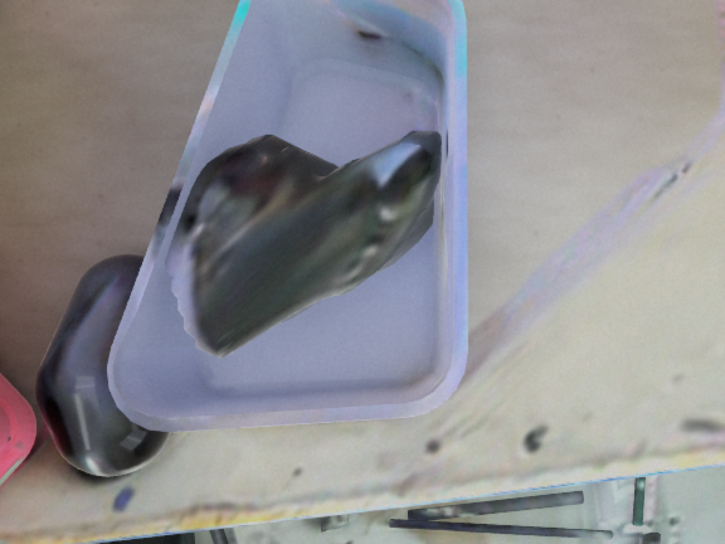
* **the surface at 202,294/the thin dark grey bar at 496,505 farther from lens:** thin dark grey bar at 496,505
* **the surface at 105,465 to the thin dark grey bar at 496,505 dist (millimeters):** 218
* **measured depth of the surface at 453,266 (millimeters):** 299
* **estimated depth of the surface at 348,14 (millimeters):** 358
* **distance between the surface at 453,266 and the surface at 176,331 (millimeters):** 130
* **estimated depth of the surface at 105,465 (millimeters):** 338
